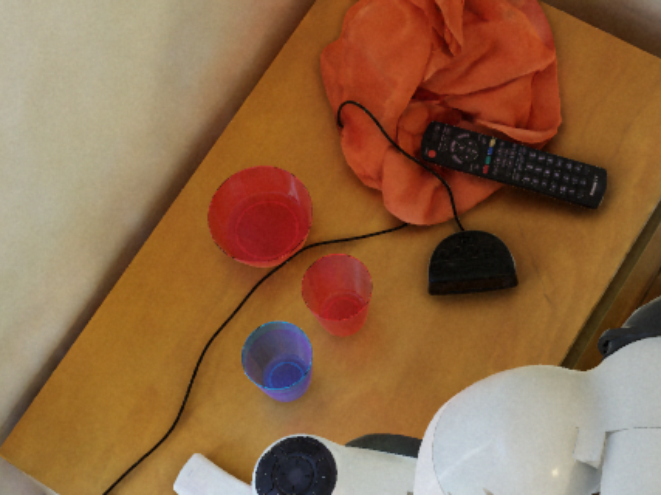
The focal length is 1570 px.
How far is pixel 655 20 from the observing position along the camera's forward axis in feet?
6.303

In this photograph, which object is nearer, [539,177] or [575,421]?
[575,421]

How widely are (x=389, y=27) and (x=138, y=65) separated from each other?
283 millimetres

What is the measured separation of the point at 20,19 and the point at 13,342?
17.26 inches

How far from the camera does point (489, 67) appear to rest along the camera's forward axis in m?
1.784

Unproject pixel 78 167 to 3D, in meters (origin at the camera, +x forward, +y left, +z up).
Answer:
(1.628, 0.263, 0.083)

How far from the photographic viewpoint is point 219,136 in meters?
1.933

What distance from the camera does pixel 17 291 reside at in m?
1.642

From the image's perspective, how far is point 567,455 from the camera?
0.991 metres

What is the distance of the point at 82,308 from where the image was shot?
5.953 ft

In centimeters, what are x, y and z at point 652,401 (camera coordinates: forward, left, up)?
(96.4, -19.8, -9.5)

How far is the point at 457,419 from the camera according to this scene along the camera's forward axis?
1.049m

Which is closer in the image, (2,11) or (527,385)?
(527,385)

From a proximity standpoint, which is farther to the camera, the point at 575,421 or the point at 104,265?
the point at 104,265

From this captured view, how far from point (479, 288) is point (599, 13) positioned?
44.9 cm

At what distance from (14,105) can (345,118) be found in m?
0.472

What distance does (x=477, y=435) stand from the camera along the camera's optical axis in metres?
1.015

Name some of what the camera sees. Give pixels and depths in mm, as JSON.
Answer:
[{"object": "black remote control", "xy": [497, 153], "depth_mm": 1779}, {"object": "blue cup", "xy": [280, 356], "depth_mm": 1752}, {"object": "red bowl", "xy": [251, 226], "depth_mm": 1815}]
